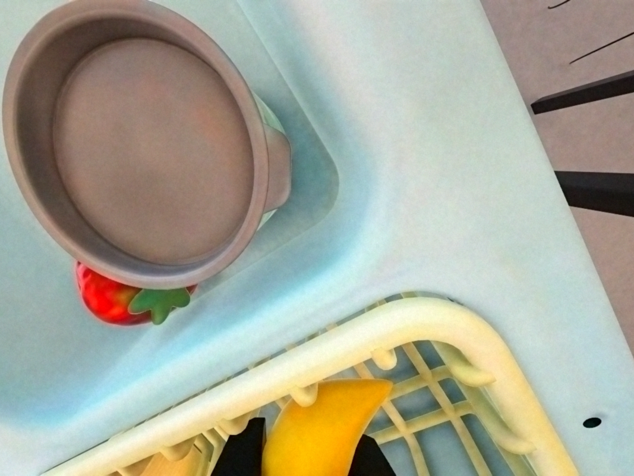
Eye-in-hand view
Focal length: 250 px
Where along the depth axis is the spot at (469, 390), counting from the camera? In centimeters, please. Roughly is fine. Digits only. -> 8
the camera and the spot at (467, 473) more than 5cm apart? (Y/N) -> Y.
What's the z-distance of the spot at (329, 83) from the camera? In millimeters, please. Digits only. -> 52
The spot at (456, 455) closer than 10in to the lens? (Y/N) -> Y.
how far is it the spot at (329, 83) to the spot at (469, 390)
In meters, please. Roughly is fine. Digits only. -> 0.10
